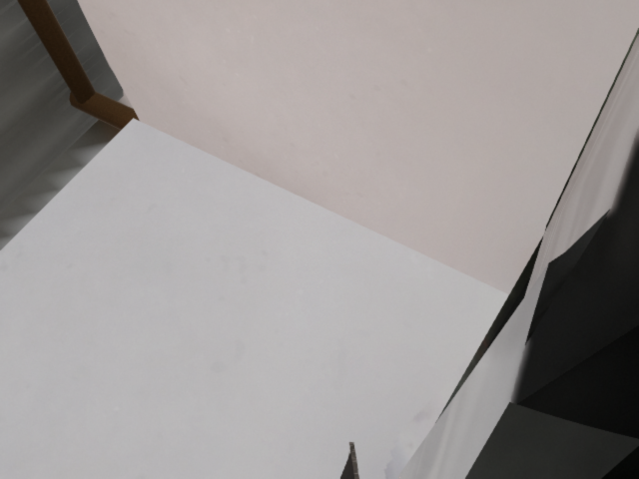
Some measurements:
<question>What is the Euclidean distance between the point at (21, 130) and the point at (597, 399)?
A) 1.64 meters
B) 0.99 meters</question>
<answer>A</answer>
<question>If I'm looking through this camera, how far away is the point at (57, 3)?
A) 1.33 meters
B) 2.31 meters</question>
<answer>A</answer>
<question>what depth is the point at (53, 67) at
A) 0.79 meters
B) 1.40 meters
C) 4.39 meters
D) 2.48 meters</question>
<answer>B</answer>
